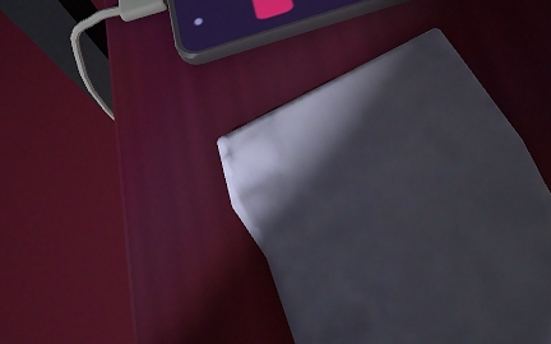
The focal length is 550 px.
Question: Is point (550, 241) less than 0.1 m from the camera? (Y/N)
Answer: N

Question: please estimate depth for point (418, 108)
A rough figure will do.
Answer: 0.19 m

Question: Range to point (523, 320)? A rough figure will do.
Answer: 0.16 m

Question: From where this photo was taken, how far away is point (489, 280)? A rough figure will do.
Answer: 0.17 m

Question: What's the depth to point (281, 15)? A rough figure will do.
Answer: 0.22 m

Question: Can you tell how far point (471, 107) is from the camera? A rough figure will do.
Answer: 0.19 m

